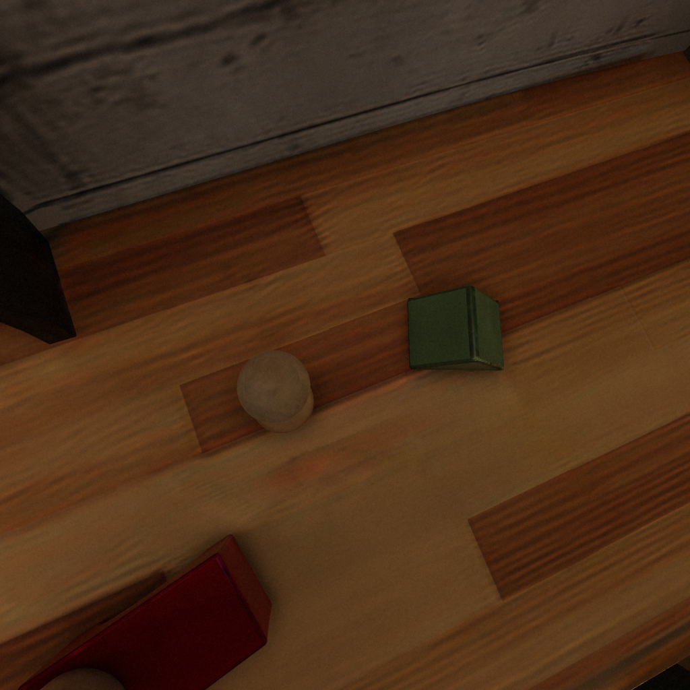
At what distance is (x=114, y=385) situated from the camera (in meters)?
0.16

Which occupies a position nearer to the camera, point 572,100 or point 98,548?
point 98,548

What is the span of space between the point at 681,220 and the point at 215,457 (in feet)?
0.78

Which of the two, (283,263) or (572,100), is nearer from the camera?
(283,263)

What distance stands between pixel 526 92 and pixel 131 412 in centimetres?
23.3

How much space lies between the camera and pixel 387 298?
181 millimetres

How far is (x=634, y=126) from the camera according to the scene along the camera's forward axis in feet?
0.70

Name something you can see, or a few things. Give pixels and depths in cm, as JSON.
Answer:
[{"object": "red arch block", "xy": [219, 587], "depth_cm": 12.4}, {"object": "green block", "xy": [457, 335], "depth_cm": 16.3}]

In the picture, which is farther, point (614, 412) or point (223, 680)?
point (614, 412)

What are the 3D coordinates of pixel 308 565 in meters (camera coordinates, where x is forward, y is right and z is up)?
(0.156, -0.013, -0.081)

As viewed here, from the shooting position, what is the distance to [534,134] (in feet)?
0.68

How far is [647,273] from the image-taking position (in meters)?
0.20

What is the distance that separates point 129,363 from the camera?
0.17 metres

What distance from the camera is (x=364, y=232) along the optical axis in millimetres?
186

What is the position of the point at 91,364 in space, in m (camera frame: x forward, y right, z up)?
(0.164, -0.097, -0.008)

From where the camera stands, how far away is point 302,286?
17.8cm

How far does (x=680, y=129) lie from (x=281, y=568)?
10.90 inches

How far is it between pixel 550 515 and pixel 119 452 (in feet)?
0.55
